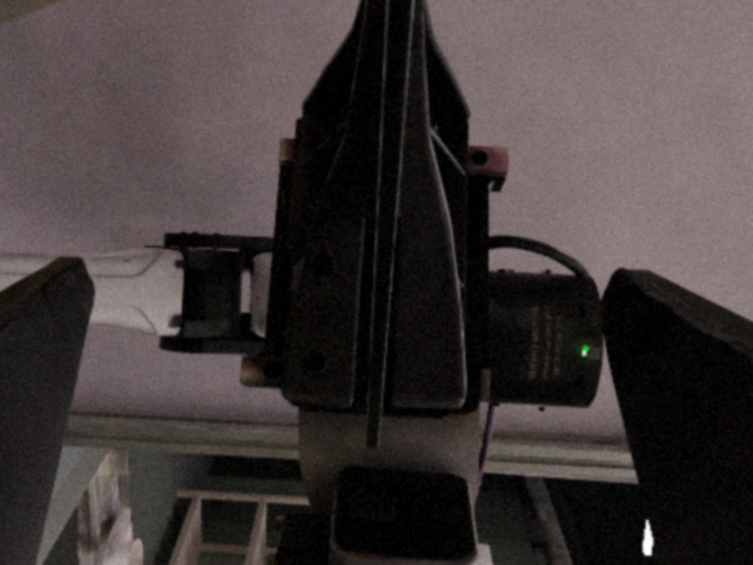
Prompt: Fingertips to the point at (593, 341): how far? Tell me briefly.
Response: approx 228 mm

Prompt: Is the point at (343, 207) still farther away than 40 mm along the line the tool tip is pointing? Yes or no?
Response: yes

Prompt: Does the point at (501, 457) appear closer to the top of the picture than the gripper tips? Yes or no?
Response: No.

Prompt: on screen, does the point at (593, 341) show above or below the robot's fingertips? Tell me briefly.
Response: The point at (593, 341) appears below the robot's fingertips in the picture.

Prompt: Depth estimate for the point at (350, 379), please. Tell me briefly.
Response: The camera is 251 mm from the point at (350, 379).

